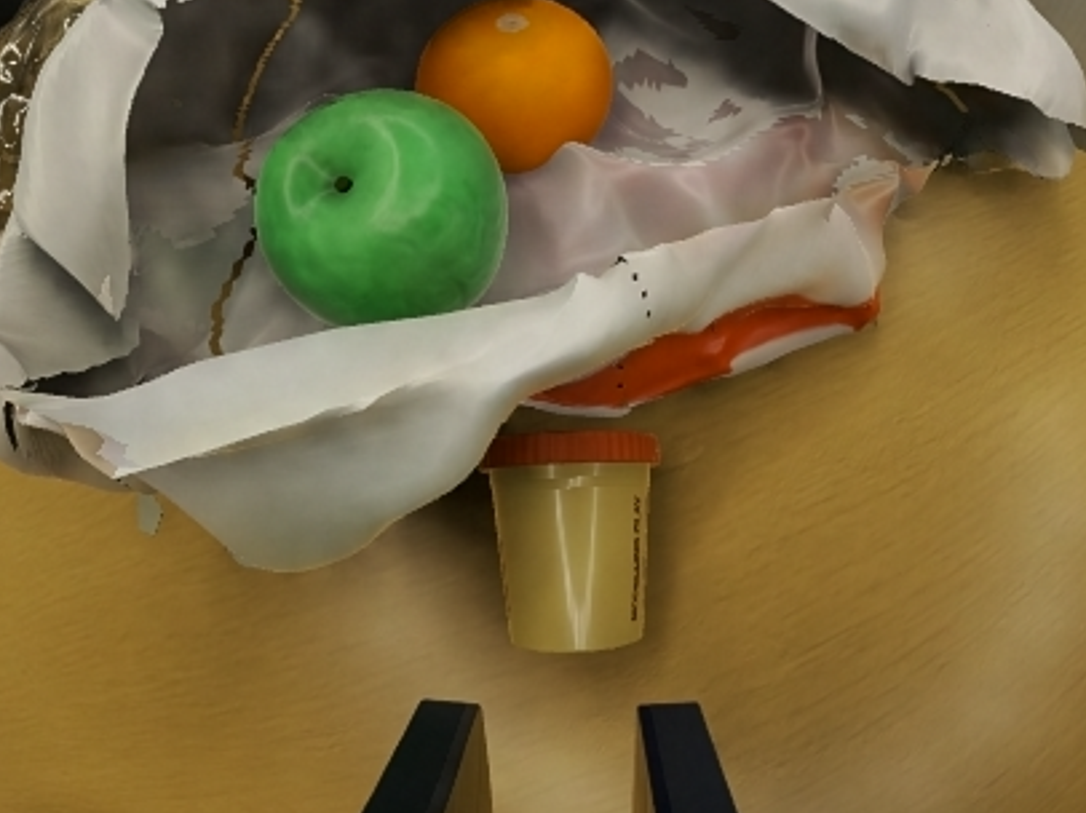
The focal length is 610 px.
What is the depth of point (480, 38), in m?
0.19
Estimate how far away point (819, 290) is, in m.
0.17
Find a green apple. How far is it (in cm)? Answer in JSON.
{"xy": [431, 223], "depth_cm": 15.2}
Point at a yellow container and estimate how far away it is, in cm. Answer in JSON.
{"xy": [579, 605], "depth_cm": 14.0}
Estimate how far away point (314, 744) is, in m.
0.15
